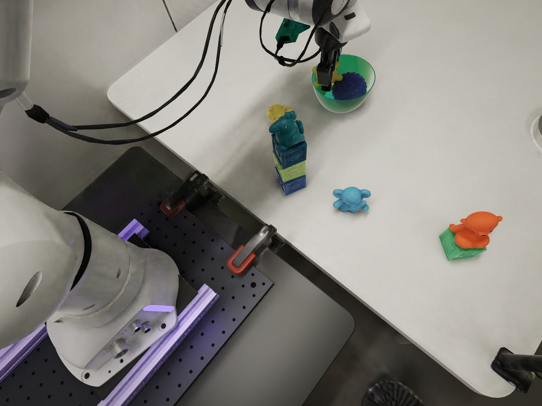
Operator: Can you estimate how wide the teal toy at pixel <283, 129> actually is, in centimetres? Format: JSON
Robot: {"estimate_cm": 6.2}
